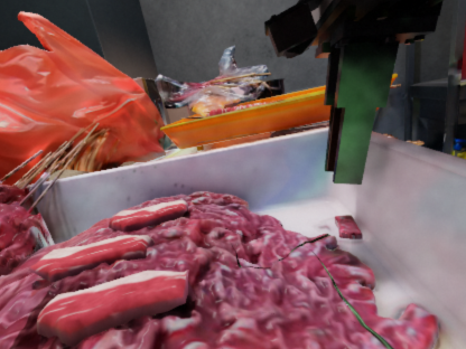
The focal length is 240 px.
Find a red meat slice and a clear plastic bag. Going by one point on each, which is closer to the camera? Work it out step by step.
Red meat slice: at (92, 312), depth: about 8.9 cm
Clear plastic bag: at (178, 91), depth: about 61.6 cm
Depths: 8.9 < 61.6
Closer: red meat slice
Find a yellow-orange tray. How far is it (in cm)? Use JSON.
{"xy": [291, 106], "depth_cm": 34.5}
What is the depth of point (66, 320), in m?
0.087
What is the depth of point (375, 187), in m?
0.154
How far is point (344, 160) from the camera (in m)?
0.148
